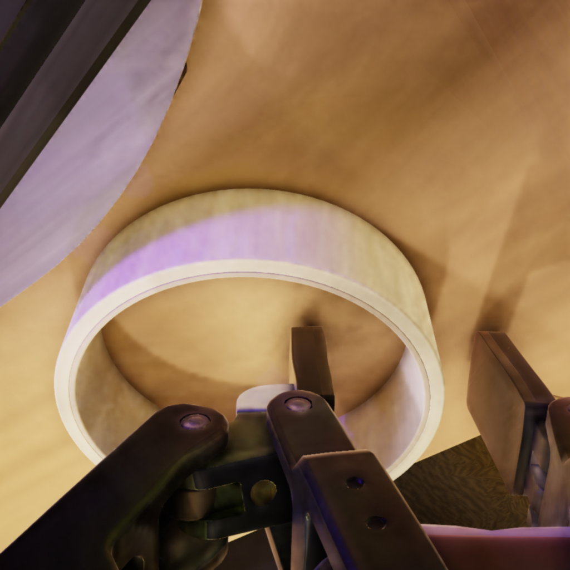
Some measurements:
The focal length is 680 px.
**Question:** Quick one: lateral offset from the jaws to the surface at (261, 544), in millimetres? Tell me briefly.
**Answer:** Around 36mm left.

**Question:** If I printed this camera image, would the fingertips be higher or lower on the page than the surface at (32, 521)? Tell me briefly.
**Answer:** In the camera image, the fingertips appear higher than the surface at (32, 521).

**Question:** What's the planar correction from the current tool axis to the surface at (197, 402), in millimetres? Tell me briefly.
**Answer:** Just 51mm left and 16mm down.

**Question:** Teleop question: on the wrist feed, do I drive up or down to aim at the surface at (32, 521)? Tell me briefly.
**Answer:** Down, as the camera sees it.

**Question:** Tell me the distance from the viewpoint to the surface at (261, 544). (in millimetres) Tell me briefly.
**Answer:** Maybe 266mm.

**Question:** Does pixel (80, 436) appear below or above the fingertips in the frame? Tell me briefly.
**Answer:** In the frame, pixel (80, 436) is below the fingertips.

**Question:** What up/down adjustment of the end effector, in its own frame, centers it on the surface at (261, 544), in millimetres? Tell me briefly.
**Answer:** 107mm down in the tool frame.

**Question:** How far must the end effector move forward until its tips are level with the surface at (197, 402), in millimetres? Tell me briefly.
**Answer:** Estimated 12mm.

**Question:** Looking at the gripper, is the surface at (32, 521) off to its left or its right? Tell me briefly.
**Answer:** For the surface at (32, 521), it's left.

